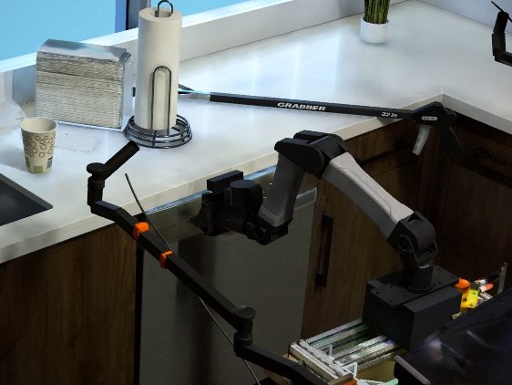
Prompt: Jaw opening for the patterned paper cup @ (38,157)?
Response: around 0.07 m

Prompt: What is the direct line distance between the white paper towel roll @ (163,37) and the paper napkin @ (75,142)?
Response: around 0.35 m

Prompt: Along whichever side is longest, how long is the patterned paper cup @ (38,157)?
Response: around 0.14 m

